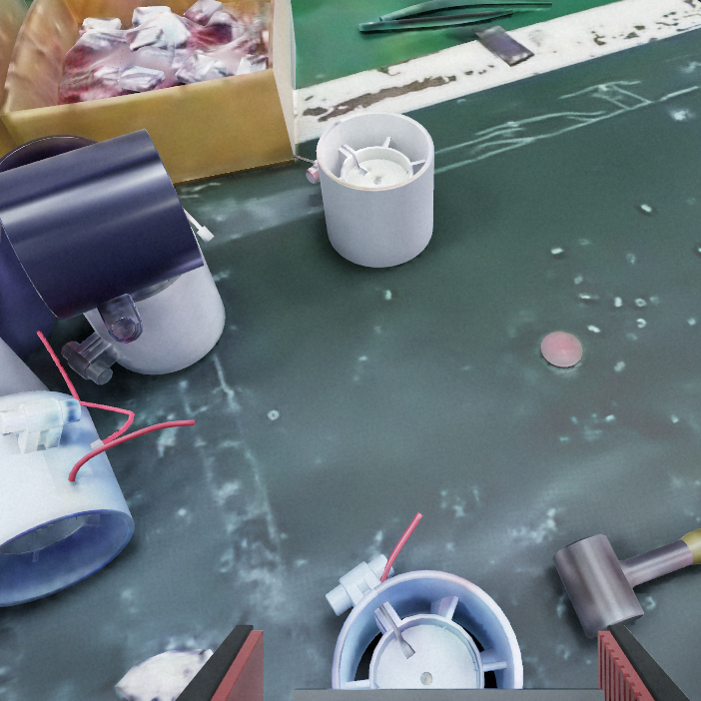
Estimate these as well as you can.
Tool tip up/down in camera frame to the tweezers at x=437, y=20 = up
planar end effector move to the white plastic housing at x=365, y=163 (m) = 0.031 to the left / 0.176 up
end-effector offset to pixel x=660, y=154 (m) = 0.139 to the right / 0.196 up / 0.208 forward
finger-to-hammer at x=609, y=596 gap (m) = 0.082
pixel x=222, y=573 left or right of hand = left
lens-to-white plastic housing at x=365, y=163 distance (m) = 0.353
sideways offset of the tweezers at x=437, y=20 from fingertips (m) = 0.010 to the right
